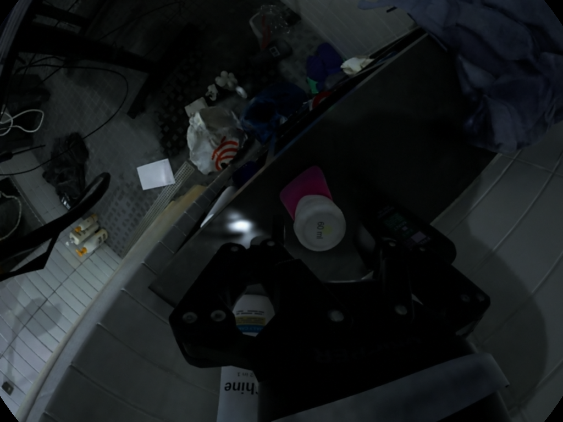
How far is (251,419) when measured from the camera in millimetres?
155

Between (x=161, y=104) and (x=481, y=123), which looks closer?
(x=481, y=123)

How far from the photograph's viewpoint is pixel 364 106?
22.8cm

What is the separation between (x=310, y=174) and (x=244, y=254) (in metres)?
0.138

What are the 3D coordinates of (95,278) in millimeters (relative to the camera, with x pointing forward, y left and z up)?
(1098, 1180, -427)

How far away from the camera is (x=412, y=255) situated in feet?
0.384

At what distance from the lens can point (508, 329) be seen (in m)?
0.115

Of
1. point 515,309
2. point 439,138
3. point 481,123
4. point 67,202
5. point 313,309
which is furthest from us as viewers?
point 67,202

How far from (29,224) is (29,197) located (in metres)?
0.233

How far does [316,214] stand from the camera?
0.164 metres

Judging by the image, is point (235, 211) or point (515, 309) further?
point (235, 211)

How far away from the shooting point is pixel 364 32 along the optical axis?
625mm

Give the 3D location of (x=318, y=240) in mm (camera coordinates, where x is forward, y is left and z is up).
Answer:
(173, -28, -22)

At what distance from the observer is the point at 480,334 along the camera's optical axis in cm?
13.6

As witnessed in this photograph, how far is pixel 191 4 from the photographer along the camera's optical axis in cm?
80.9

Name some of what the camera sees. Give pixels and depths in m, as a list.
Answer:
- white carrier bag (218,144): 0.908 m
- pink bottle (301,196): 0.201 m
- clear plastic bag (260,23): 0.806 m
- white paper sheet (159,172): 1.156 m
- blue plastic bag (270,112): 0.950 m

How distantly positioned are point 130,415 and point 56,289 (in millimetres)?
1287

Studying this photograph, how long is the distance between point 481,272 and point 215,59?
1.244 meters
